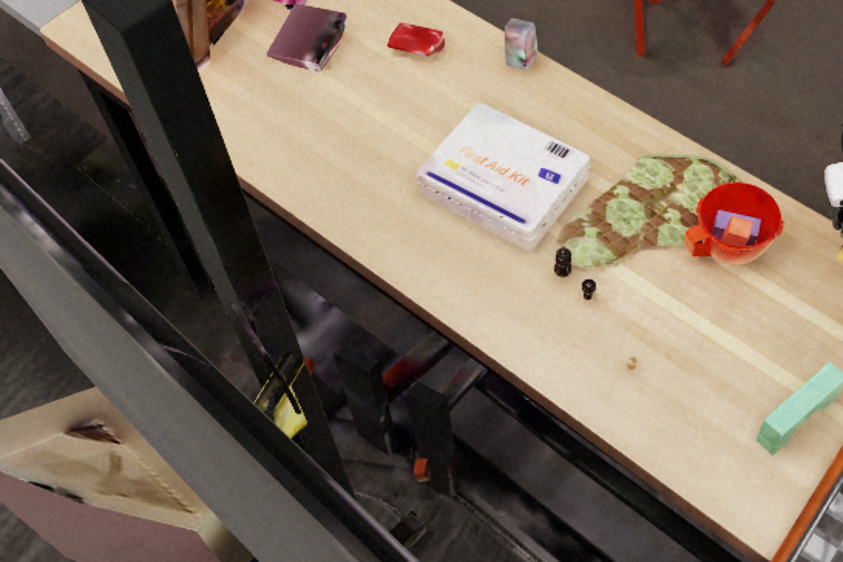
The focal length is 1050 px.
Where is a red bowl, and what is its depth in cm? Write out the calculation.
Pixel: (726, 201)
Edges: (698, 215), (780, 232)
Size in the image = sqrt((780 - 698)**2 + (232 - 215)**2) = 84 px
Real size ~ 14.7 cm
Depth = focal length * real size / size in the image = 1050 * 14.7 / 84 = 183.8 cm
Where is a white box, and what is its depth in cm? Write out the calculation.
Pixel: (507, 201)
Edges: (442, 142), (565, 207)
Size in the image = sqrt((565 - 442)**2 + (207 - 142)**2) = 139 px
Real size ~ 25.4 cm
Depth = focal length * real size / size in the image = 1050 * 25.4 / 139 = 191.9 cm
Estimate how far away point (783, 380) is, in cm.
169.4
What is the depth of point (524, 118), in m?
2.001
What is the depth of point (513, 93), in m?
2.035
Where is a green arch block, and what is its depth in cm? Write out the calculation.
Pixel: (815, 394)
Edges: (761, 444), (841, 372)
Size in the image = sqrt((841 - 761)**2 + (444 - 372)**2) = 108 px
Real size ~ 16.6 cm
Depth = focal length * real size / size in the image = 1050 * 16.6 / 108 = 161.4 cm
